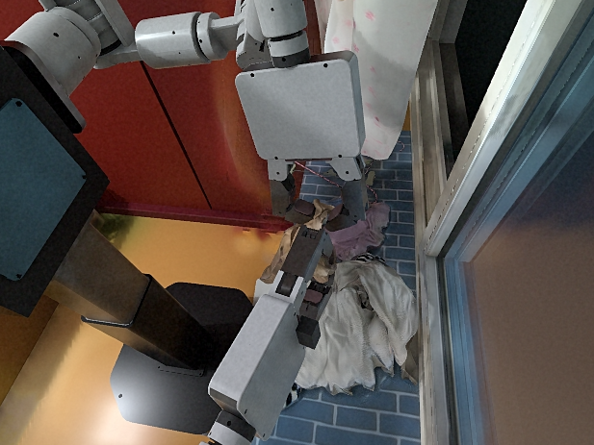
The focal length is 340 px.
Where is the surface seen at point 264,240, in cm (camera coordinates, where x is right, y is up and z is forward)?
(-17.6, -9.7, 183.9)

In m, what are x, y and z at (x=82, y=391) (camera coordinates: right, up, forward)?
(-0.922, -0.727, 1.485)

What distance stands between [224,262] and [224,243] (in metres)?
0.117

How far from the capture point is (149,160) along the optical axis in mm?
1614

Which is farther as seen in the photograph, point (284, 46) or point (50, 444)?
point (50, 444)

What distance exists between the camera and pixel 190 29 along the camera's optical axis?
64.1cm

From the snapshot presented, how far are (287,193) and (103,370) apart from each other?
1.472 metres

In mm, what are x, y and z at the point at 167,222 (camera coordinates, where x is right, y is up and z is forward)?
(-741, 1, 1956)

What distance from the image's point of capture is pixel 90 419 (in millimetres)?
1422

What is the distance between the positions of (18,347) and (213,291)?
0.921 meters

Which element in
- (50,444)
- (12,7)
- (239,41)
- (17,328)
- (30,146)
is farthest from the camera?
(17,328)

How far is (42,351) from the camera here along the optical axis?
62.87 inches

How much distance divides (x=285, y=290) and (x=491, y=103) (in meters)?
0.365

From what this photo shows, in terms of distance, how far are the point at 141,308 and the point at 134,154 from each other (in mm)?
986

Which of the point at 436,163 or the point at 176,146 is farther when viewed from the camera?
the point at 176,146

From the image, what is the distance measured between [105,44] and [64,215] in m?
0.366

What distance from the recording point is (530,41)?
0.356 metres

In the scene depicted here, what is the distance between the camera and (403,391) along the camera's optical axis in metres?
0.686

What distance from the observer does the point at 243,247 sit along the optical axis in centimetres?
182.5

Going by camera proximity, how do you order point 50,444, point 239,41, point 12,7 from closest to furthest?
1. point 239,41
2. point 12,7
3. point 50,444

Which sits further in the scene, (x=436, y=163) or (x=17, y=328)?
(x=17, y=328)

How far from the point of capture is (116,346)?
1.583 meters

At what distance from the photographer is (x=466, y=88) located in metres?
1.894
